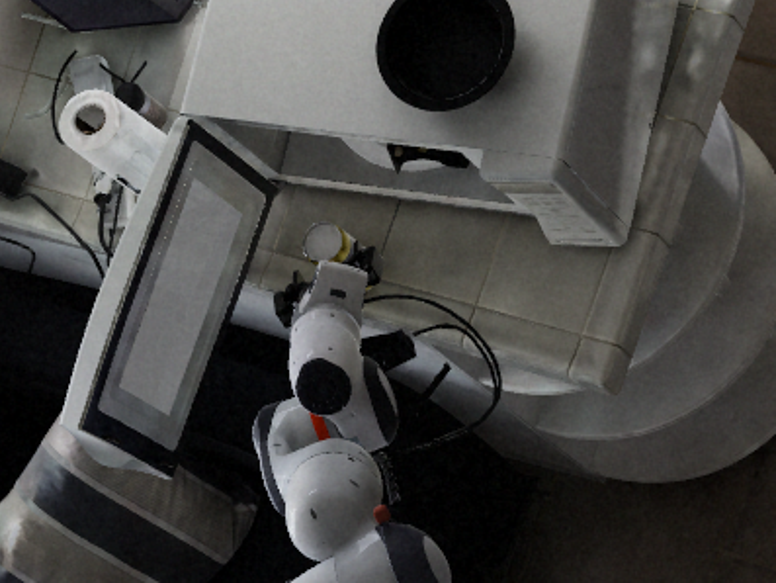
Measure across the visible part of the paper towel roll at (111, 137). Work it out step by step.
Actual span: about 8.8 cm
Edges: (92, 164), (131, 109)
Span in pixels = sqrt((131 - 92)^2 + (164 - 109)^2) = 67 px
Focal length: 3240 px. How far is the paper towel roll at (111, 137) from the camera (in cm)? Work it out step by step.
Depth = focal length * actual span / span in pixels = 3240 * 8.8 / 67 = 425.6 cm
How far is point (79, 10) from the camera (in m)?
4.454
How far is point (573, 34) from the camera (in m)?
3.983
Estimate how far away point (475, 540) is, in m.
4.966
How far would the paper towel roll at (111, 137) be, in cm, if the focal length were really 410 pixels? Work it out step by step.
Depth = focal length * actual span / span in pixels = 410 * 8.8 / 67 = 53.9 cm
